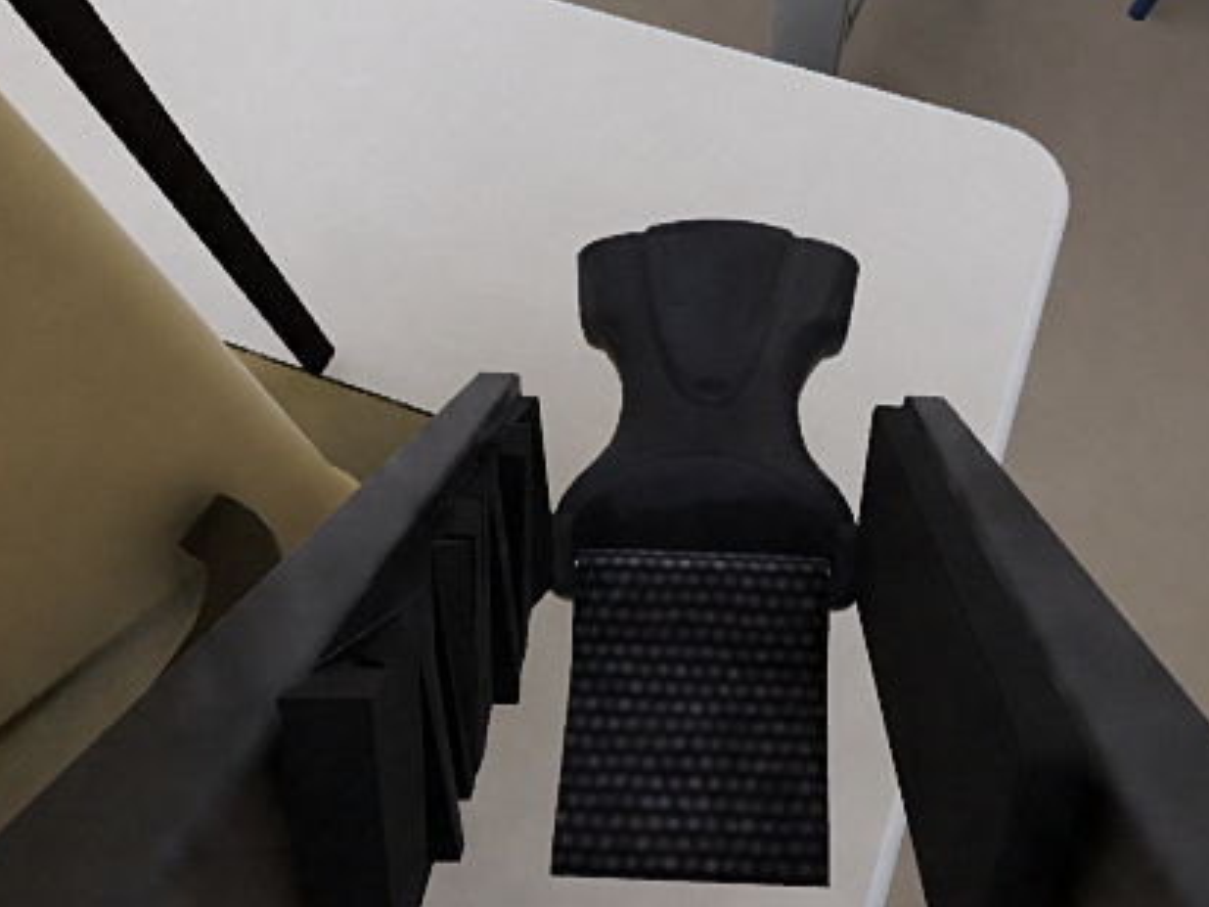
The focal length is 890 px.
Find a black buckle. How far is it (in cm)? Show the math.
Location: (717, 371)
Edges: (690, 882), (718, 217)
Apparent span = √((718 − 690)² + (882 − 217)²) = 666 px
True span ≈ 6.8 cm
Depth = focal length × true span / apparent span = 890 × 6.8 / 666 = 9.1 cm
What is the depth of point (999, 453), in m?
0.21
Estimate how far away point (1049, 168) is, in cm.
24.6
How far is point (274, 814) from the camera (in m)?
0.04
